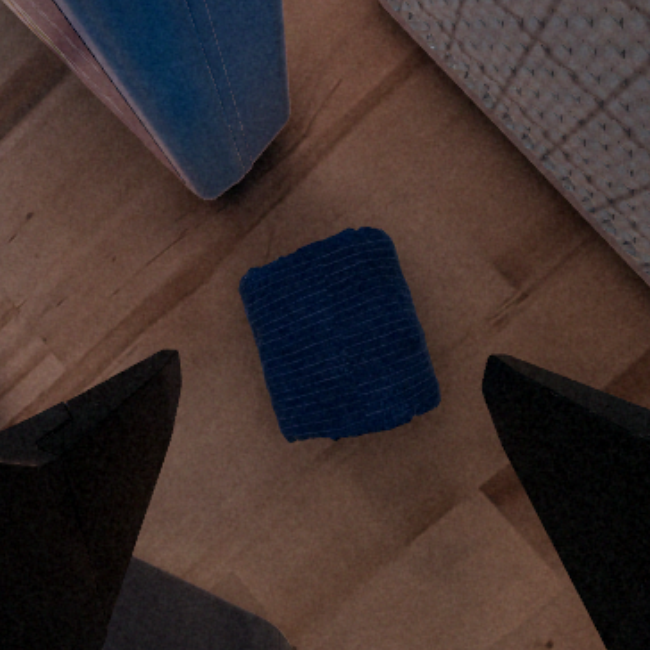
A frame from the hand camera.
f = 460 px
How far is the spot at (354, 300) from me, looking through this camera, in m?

About 0.122 metres.

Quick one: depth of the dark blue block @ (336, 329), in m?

0.122 metres, roughly.

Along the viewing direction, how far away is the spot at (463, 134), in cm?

Maybe 17.8 centimetres.

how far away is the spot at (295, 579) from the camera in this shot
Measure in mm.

It's roughly 163 millimetres from the lens.

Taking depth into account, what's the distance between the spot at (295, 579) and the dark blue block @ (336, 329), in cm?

I'd say 10.1 centimetres.

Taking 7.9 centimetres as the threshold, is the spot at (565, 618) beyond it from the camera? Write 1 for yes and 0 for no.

1

